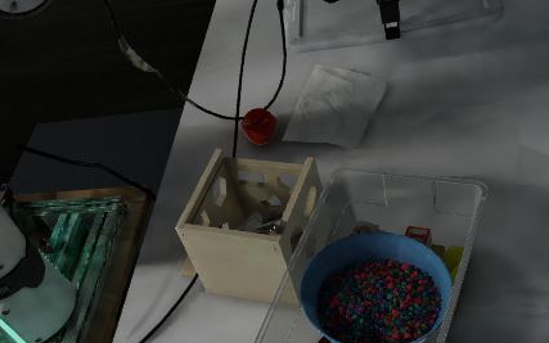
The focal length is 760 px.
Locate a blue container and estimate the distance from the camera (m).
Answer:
[316,294], 0.912 m

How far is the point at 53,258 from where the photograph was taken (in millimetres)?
1306

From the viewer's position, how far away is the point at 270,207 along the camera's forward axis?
1.076 m

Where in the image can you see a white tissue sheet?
(327, 100)

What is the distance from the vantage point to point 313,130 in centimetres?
121.3

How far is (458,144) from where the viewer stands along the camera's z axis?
1.124 meters

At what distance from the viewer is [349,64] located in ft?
4.343

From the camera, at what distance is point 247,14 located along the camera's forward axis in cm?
151.6

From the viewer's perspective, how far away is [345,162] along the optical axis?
45.50 inches

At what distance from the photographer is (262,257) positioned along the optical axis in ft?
3.015
